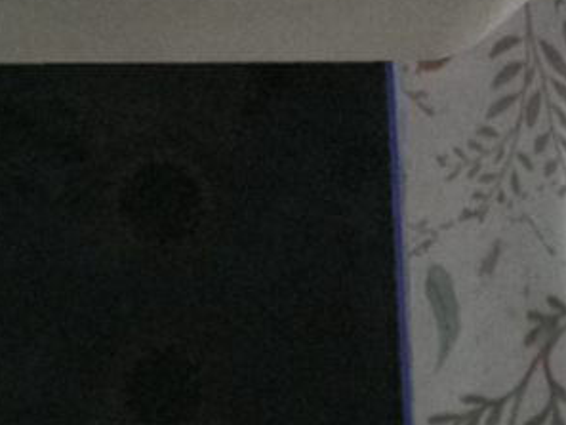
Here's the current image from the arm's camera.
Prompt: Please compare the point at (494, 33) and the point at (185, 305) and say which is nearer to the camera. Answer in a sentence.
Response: Measured from the camera, the closer of the point at (494, 33) and the point at (185, 305) is the point at (185, 305).

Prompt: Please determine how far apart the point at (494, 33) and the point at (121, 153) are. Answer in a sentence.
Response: Measured point to point, the point at (494, 33) and the point at (121, 153) are 0.134m apart.

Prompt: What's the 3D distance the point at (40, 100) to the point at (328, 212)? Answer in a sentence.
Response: The vector from the point at (40, 100) to the point at (328, 212) has a length of 0.044m.

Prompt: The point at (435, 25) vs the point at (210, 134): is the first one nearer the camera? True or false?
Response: True.

